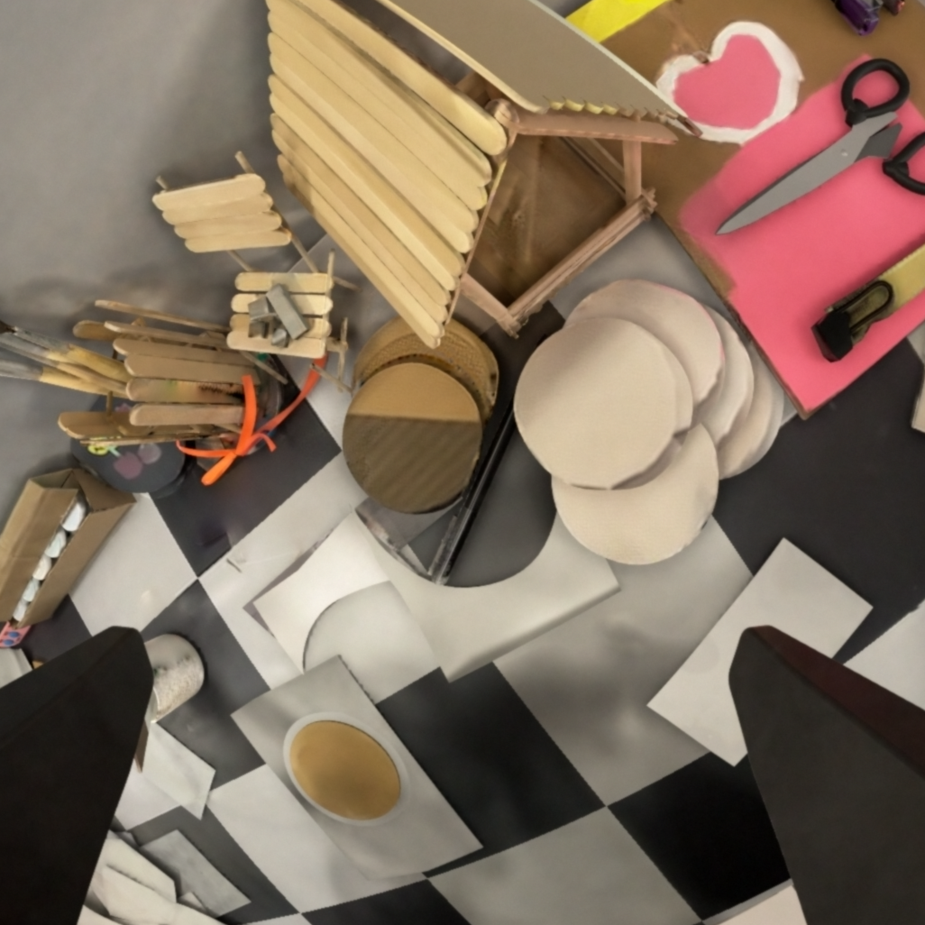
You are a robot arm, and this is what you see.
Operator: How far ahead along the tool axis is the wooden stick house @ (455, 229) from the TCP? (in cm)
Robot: 11.7 centimeters.
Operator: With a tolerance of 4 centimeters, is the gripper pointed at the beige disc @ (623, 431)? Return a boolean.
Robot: false
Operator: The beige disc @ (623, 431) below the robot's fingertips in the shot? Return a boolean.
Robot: False.
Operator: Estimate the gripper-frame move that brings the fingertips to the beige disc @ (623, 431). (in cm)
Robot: Move the gripper 8.1 centimeters right, 2.5 centimeters down and 18.0 centimeters forward.
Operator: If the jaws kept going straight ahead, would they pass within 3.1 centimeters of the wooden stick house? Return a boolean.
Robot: false
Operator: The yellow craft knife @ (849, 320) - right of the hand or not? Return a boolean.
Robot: true
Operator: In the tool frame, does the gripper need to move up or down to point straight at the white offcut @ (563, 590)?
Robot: To aim directly at the white offcut @ (563, 590), the end effector must shift, in its own frame, down.
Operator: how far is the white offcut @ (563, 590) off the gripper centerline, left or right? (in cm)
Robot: For the white offcut @ (563, 590): 6.4 centimeters right.
